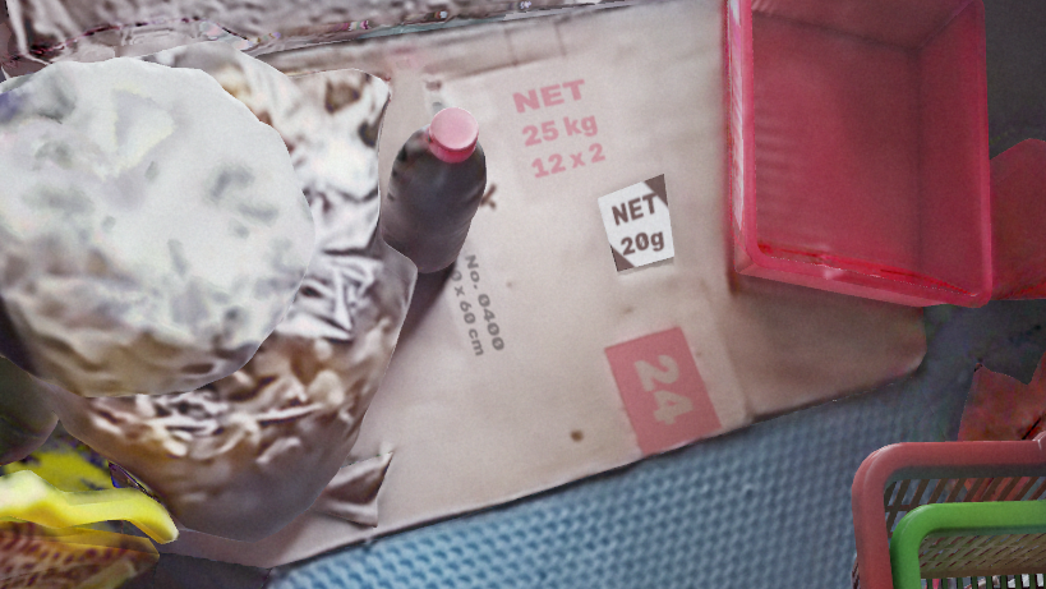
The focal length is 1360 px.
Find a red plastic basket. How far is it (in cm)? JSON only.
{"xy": [855, 184], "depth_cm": 120.3}
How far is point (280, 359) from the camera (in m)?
0.872
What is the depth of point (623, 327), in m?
1.098
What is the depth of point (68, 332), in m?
0.776
